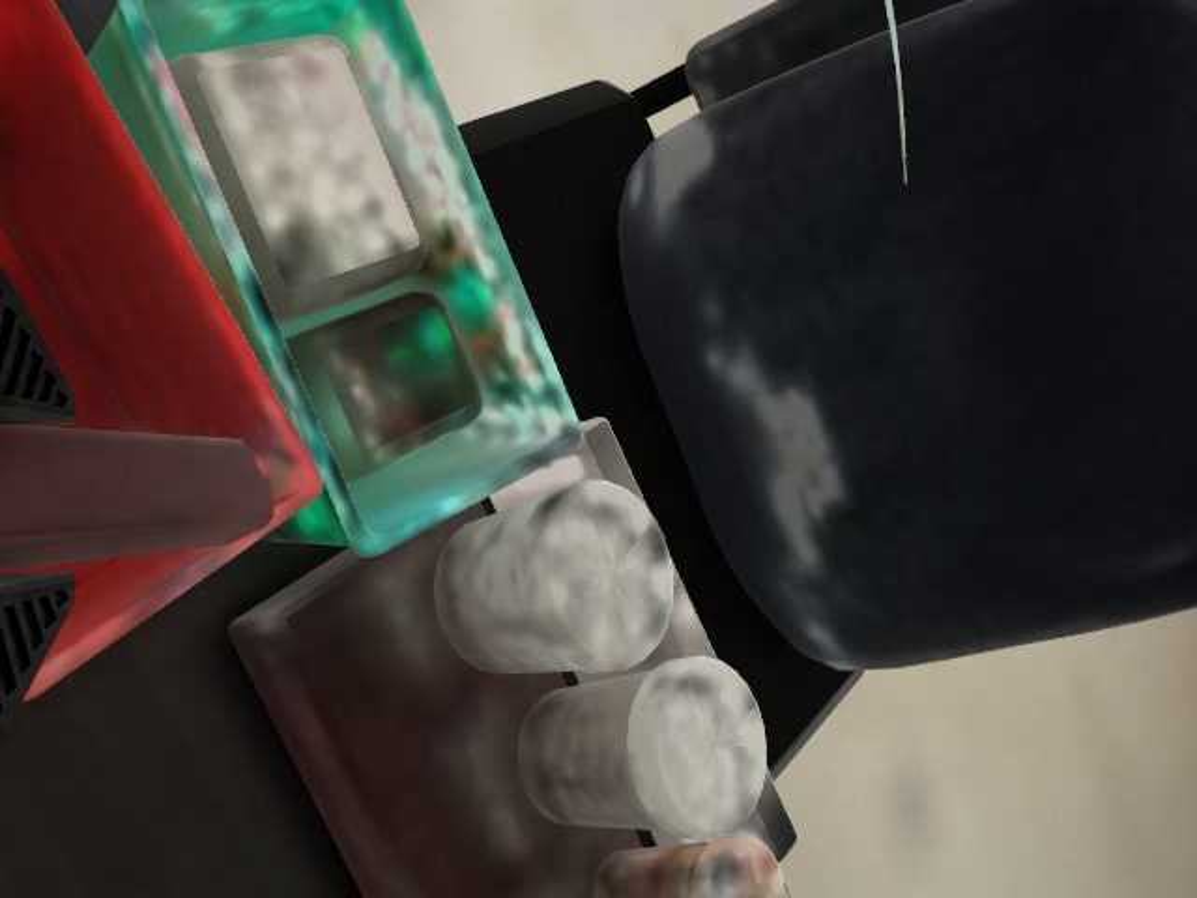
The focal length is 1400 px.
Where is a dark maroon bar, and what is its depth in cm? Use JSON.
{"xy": [201, 481], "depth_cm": 25.7}
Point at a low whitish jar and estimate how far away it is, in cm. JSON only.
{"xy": [496, 631], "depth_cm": 37.4}
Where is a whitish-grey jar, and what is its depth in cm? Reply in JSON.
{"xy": [584, 723], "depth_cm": 38.4}
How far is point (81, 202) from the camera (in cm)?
33.0
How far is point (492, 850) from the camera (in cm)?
38.9
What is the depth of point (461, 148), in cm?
39.2
